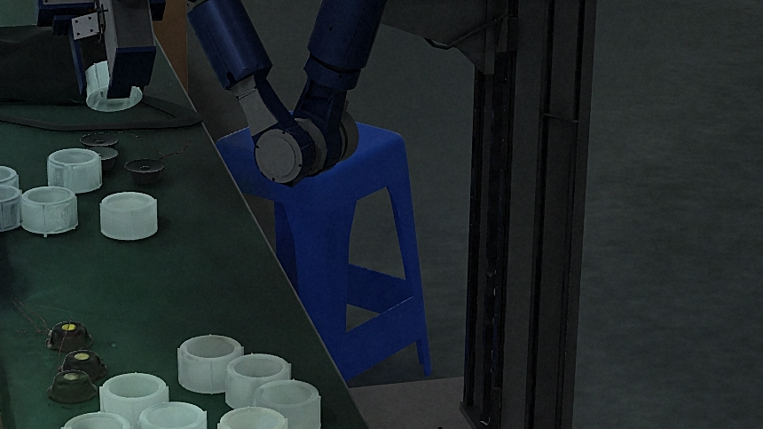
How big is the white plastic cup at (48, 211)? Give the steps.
True size ≈ 6.6 cm
Endpoints: (21, 212), (77, 210)
Size in pixels = sqrt((77 - 21)^2 + (212 - 210)^2) = 56 px
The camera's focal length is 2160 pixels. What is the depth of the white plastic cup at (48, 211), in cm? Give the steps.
Depth = focal length * true size / size in pixels = 2160 * 6.6 / 56 = 254.6 cm
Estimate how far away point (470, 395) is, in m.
2.974
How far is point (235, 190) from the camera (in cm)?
273.3
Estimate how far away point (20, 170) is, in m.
2.774
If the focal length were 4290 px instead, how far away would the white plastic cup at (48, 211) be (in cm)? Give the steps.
Depth = focal length * true size / size in pixels = 4290 * 6.6 / 56 = 505.6 cm
